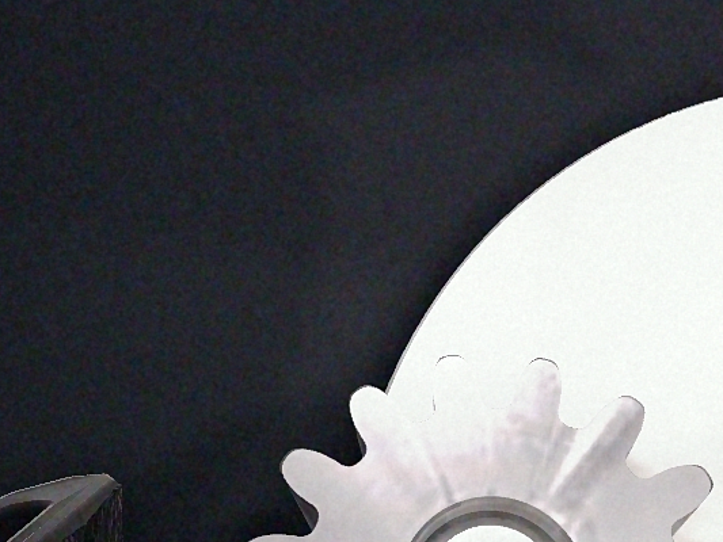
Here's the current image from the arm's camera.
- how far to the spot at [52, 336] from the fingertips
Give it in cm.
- approximately 6.3cm
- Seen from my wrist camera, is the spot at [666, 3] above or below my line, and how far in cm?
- up: 4.8cm
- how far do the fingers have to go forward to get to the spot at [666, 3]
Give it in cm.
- approximately 7.0cm
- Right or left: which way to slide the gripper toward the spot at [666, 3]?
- right
